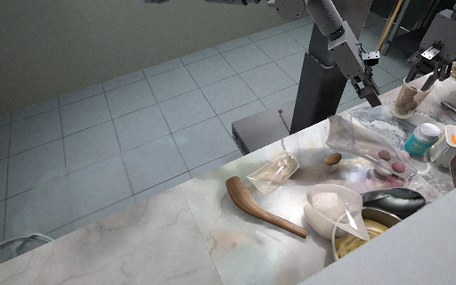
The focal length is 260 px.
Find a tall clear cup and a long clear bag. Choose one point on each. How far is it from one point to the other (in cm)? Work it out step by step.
Tall clear cup: pixel (413, 96), depth ≈ 82.1 cm
Long clear bag: pixel (342, 138), depth ≈ 67.5 cm
Gap across the image ≈ 31.3 cm
Depth gap = 82.1 - 67.5 = 14.6 cm
Straight-line distance = √(gap across the image² + depth gap²) = √(31.3² + 14.6²) = 34.5 cm
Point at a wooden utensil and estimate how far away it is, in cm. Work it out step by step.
Position in the image: (254, 209)
Opposite edges: (225, 182), (289, 232)
Apparent size = √((289 - 225)² + (232 - 182)²) = 81 px
Real size ≈ 21.3 cm
Depth = focal length · real size / apparent size = 260 · 21.3 / 81 = 68.4 cm
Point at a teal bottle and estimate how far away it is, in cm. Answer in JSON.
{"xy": [419, 149], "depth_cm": 78.3}
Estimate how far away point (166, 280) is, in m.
0.63
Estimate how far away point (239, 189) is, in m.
0.71
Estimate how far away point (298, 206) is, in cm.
73.0
